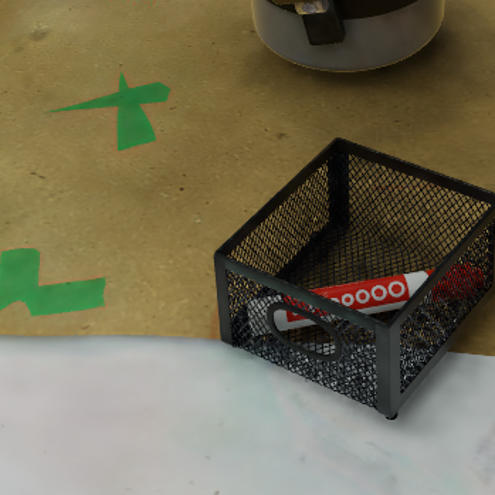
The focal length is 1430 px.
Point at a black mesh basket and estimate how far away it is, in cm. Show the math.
Pixel: (236, 332)
Edges: (252, 217), (473, 320)
Size in the image = sqrt((473 - 252)^2 + (320 - 217)^2) = 244 px
True size: about 12.2 cm
Depth = focal length * true size / size in the image = 1430 * 12.2 / 244 = 71.5 cm
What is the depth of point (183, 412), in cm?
69.7
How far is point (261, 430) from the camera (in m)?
0.686
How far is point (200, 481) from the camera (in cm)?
66.7
